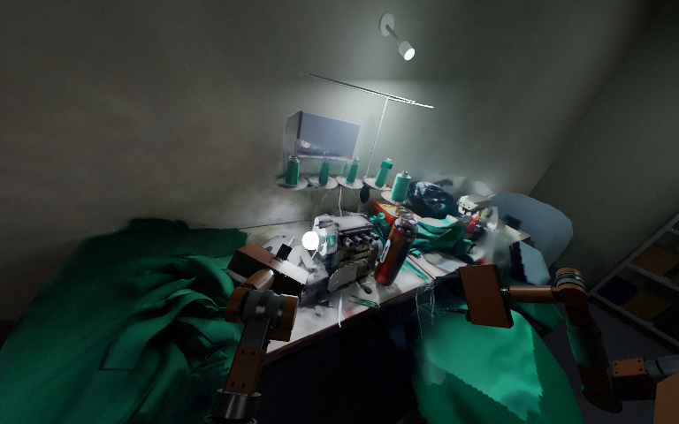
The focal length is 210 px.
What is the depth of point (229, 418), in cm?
21.9
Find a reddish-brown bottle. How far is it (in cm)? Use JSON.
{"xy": [403, 246], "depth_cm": 71.3}
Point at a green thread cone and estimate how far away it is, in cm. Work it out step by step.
Pixel: (291, 179)
Edges: (291, 185), (294, 156)
Apparent size = √((294 - 291)² + (185 - 156)²) = 29 px
True size ≈ 11.9 cm
Distance = focal length × true size / apparent size = 210 × 11.9 / 29 = 86.2 cm
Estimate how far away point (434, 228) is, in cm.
110.4
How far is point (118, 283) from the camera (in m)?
0.506
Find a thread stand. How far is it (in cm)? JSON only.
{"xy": [280, 181], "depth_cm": 88.9}
